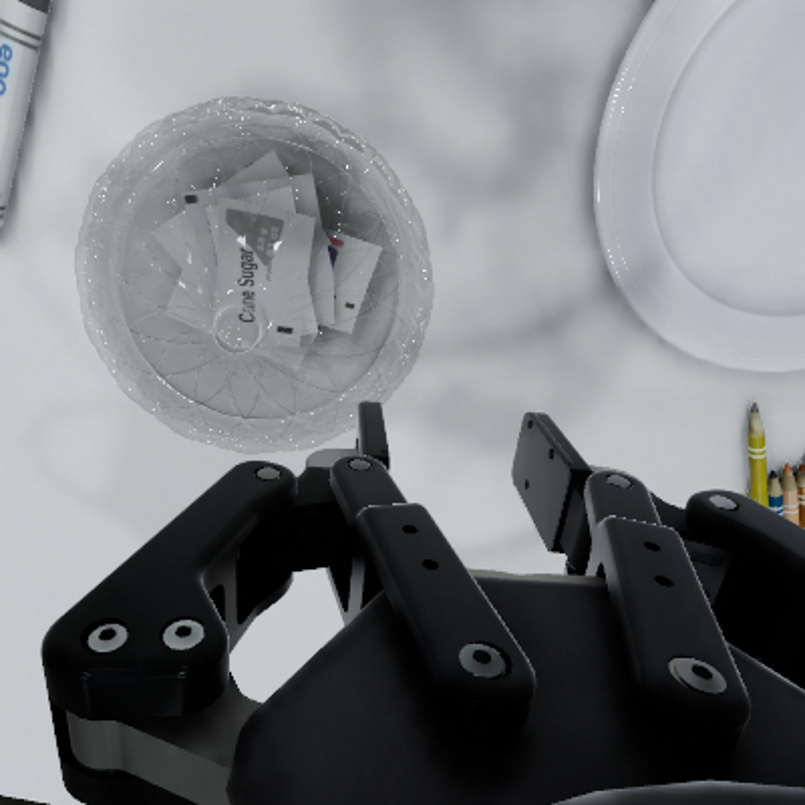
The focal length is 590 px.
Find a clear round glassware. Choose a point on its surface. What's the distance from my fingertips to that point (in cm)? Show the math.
Where the fingertips would meet: pixel (446, 435), depth ≈ 17.1 cm
Clear round glassware: pixel (234, 327), depth ≈ 16.5 cm
Forward = object depth − fingertip depth = 16.5 − 17.1 = -0.6 cm
Right of the fingertips ≈ -6.0 cm
Down from the fingertips ≈ -3.1 cm
Distance = √(forward² + right² + down²) = √((-0.6)² + (-6.0)² + (-3.1)²) = 6.8 cm
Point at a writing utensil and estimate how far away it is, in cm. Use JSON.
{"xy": [755, 465], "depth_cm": 29.2}
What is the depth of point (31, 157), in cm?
24.8
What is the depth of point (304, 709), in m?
0.07
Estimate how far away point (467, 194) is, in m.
0.25
